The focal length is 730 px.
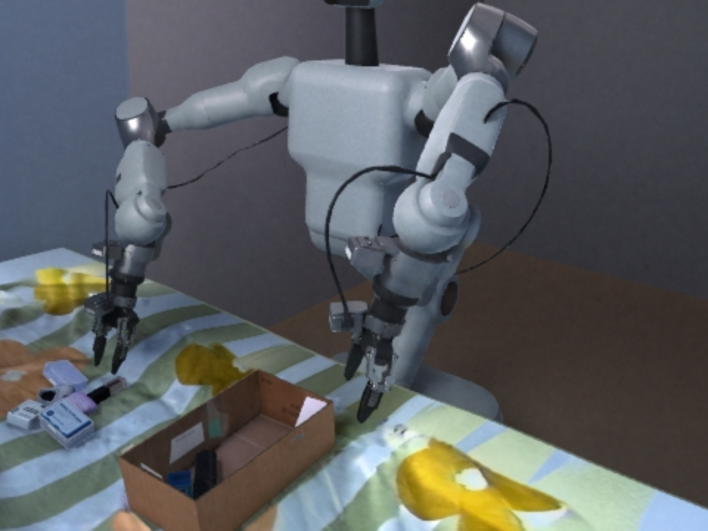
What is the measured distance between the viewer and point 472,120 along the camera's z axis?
97.5cm

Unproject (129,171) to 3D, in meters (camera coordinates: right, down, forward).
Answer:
(-0.464, -0.193, 1.495)

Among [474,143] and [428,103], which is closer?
[474,143]

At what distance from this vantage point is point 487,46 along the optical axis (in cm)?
106.5

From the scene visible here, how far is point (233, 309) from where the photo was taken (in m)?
2.826

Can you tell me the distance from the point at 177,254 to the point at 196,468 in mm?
1399

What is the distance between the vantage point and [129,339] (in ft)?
4.663

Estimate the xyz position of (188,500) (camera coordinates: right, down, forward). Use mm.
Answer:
(-239, 339, 1046)

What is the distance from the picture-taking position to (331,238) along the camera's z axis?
5.507ft

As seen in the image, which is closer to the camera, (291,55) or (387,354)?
(387,354)

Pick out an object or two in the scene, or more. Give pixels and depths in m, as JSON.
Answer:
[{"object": "cardboard box", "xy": [275, 427], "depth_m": 1.348}]

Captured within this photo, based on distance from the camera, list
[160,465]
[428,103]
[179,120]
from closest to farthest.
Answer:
[160,465]
[428,103]
[179,120]

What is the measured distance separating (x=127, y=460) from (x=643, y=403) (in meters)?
2.068

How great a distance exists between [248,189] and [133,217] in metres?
1.361

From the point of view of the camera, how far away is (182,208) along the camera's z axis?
2.474 m

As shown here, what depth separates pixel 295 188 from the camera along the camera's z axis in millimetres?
2961

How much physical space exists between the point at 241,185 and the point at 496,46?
1.714 meters

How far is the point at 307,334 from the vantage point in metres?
3.004
